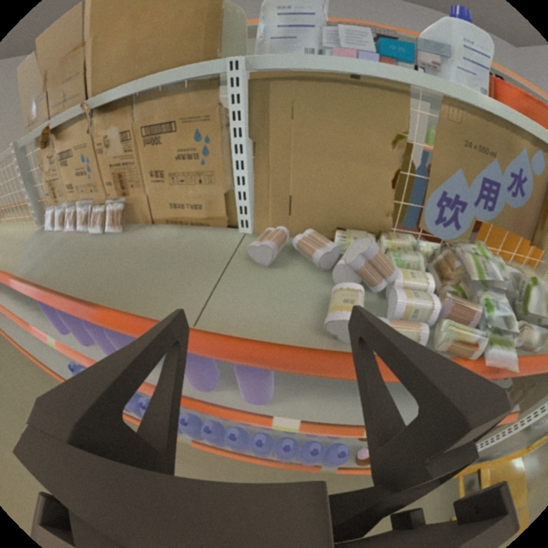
the green white packet at pixel (470, 252) left/right from fingers (centimeters; use signs: + is right): 34.4
the heart swab tub at pixel (277, 235) left/right from fingers (centimeters; positive means right): 1.9
pixel (430, 280) left/right from fingers (centimeters; positive means right): 26.3
pixel (369, 282) left/right from fingers (centimeters; count right as positive): 15.3
pixel (247, 198) left/right from fingers (centimeters; use signs: + is right): -3.9
end effector to the heart swab tub at pixel (277, 235) axial (centimeters): 32.8
